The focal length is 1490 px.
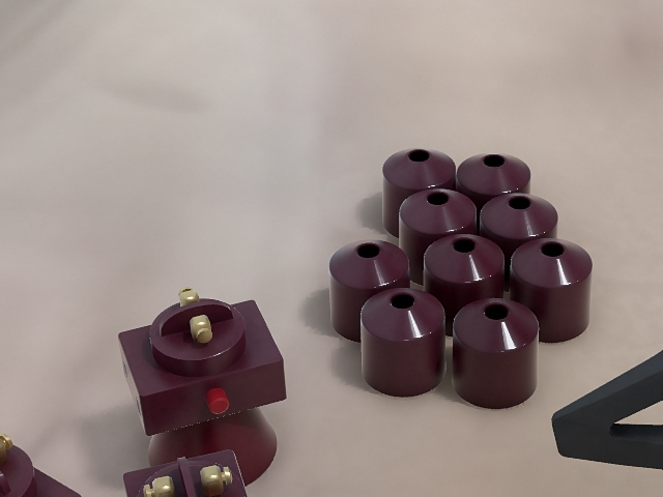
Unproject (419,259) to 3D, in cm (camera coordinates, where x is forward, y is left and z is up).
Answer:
(56.7, -3.3, -0.4)

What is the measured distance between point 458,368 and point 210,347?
9.6cm

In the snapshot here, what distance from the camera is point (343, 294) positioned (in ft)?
1.770

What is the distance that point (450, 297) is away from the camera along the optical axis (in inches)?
21.22

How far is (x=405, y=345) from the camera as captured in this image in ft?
1.676

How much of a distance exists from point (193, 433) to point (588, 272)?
155mm

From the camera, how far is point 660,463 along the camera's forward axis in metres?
0.410

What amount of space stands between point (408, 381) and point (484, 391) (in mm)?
27

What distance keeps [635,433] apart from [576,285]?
0.423 feet

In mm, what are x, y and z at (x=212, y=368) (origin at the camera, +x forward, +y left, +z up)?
(469, 37, -38)

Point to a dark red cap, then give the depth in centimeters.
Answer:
[551,296], 53.2 centimeters

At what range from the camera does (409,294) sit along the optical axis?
0.521 meters

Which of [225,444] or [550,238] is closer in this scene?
[225,444]

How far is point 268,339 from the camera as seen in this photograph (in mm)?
482

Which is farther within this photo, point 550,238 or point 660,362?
point 550,238

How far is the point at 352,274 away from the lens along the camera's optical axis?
0.537m

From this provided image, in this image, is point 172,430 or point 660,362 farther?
point 172,430

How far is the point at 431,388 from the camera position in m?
0.527
